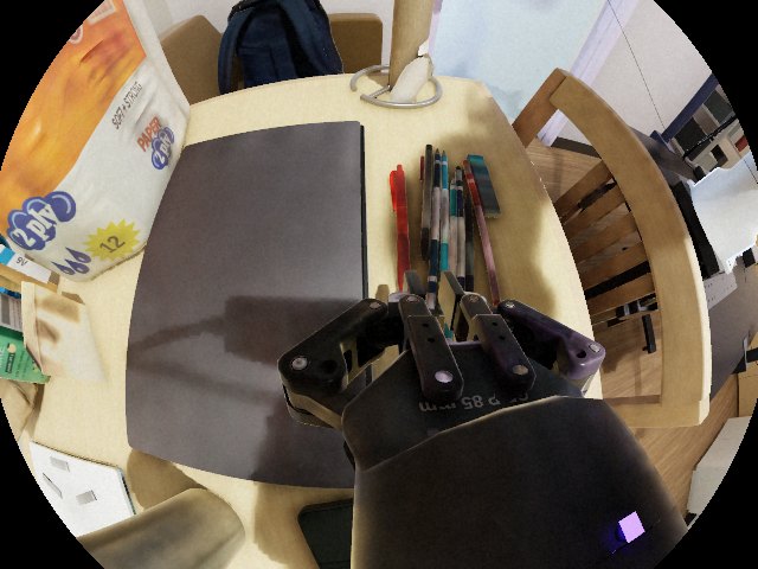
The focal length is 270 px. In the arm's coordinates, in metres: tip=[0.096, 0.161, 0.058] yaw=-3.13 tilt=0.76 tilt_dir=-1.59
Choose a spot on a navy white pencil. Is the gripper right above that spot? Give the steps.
Navy white pencil: at (462, 247)
Where the gripper would land: (414, 304)
Offset right in the picture ≈ 0.043 m
Offset up in the picture ≈ 0.052 m
Picture right, in the arm's axes = (cos(yaw), sin(yaw)) = (cos(-3.13), sin(-3.13)) = (-1.000, -0.012)
Picture up, in the arm's axes = (-sin(yaw), cos(yaw)) = (0.012, -1.000)
Move = offset right · picture right + offset up · picture up = 0.043 · (-1.000, -0.012) + 0.052 · (0.012, -1.000) = (-0.042, -0.053) m
Goal = tip + move = (0.096, 0.161) + (-0.042, -0.053) = (0.054, 0.108) m
Distance to move = √((-0.042)² + (-0.053)²) = 0.068 m
Lined up (within 0.02 m)? 0.068 ≥ 0.02, so no
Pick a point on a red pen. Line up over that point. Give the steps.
Red pen: at (400, 189)
Where the gripper would land: (414, 304)
Offset right in the picture ≈ -0.012 m
Offset up in the picture ≈ 0.108 m
Picture right, in the arm's axes = (cos(yaw), sin(yaw)) = (cos(-3.13), sin(-3.13)) = (-1.000, -0.012)
Picture up, in the arm's axes = (-sin(yaw), cos(yaw)) = (0.012, -1.000)
Move = offset right · picture right + offset up · picture up = -0.012 · (-1.000, -0.012) + 0.108 · (0.012, -1.000) = (0.013, -0.108) m
Goal = tip + move = (0.096, 0.161) + (0.013, -0.108) = (0.109, 0.053) m
Distance to move = √(0.013² + (-0.108)²) = 0.109 m
Lined up to begin with (within 0.02 m)? 0.109 ≥ 0.02, so no
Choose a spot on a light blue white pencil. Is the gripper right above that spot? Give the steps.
Light blue white pencil: at (445, 202)
Where the gripper would land: (414, 304)
Offset right in the picture ≈ 0.032 m
Offset up in the picture ≈ 0.099 m
Picture right, in the arm's axes = (cos(yaw), sin(yaw)) = (cos(-3.13), sin(-3.13)) = (-1.000, -0.012)
Picture up, in the arm's axes = (-sin(yaw), cos(yaw)) = (0.012, -1.000)
Move = offset right · picture right + offset up · picture up = 0.032 · (-1.000, -0.012) + 0.099 · (0.012, -1.000) = (-0.031, -0.099) m
Goal = tip + move = (0.096, 0.161) + (-0.031, -0.099) = (0.065, 0.062) m
Distance to move = √((-0.031)² + (-0.099)²) = 0.104 m
Lined up (within 0.02 m)? 0.104 ≥ 0.02, so no
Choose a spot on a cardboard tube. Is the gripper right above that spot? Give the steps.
Cardboard tube: at (409, 17)
Where the gripper would land: (414, 304)
Offset right in the picture ≈ -0.007 m
Offset up in the picture ≈ 0.293 m
Picture right, in the arm's axes = (cos(yaw), sin(yaw)) = (cos(-3.13), sin(-3.13)) = (-1.000, -0.012)
Picture up, in the arm's axes = (-sin(yaw), cos(yaw)) = (0.012, -1.000)
Move = offset right · picture right + offset up · picture up = -0.007 · (-1.000, -0.012) + 0.293 · (0.012, -1.000) = (0.011, -0.293) m
Goal = tip + move = (0.096, 0.161) + (0.011, -0.293) = (0.107, -0.132) m
Distance to move = √(0.011² + (-0.293)²) = 0.293 m
Lined up (within 0.02 m)? 0.293 ≥ 0.02, so no
